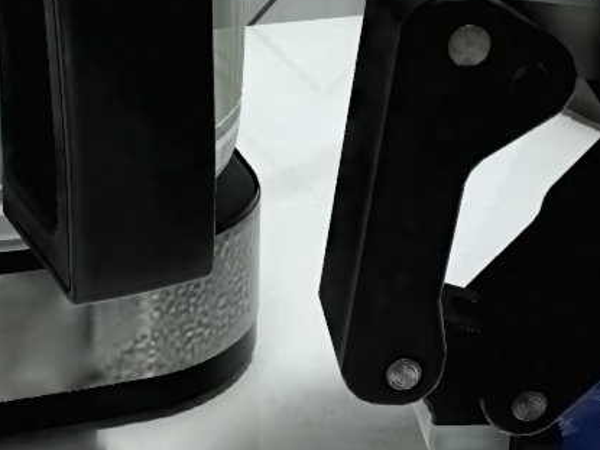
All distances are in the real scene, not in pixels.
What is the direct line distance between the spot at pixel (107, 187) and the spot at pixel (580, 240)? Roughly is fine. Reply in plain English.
~0.07 m
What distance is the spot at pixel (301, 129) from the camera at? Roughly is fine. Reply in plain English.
Roughly 0.45 m.
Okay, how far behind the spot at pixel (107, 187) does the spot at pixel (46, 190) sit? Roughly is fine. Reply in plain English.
by 0.03 m
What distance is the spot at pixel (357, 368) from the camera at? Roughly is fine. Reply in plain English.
Close to 0.16 m.
